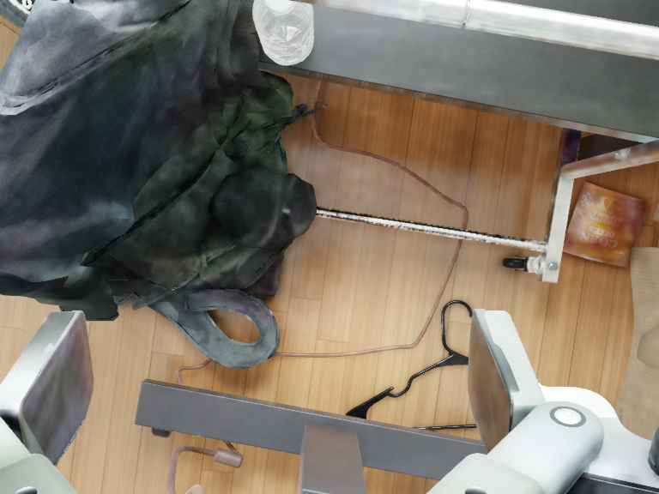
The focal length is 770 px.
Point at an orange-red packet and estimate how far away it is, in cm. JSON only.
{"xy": [589, 229], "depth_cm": 134.9}
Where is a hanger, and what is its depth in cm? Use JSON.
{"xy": [453, 358], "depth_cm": 137.4}
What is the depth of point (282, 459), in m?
1.379
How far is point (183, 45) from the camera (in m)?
0.776
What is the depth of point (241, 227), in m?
1.230
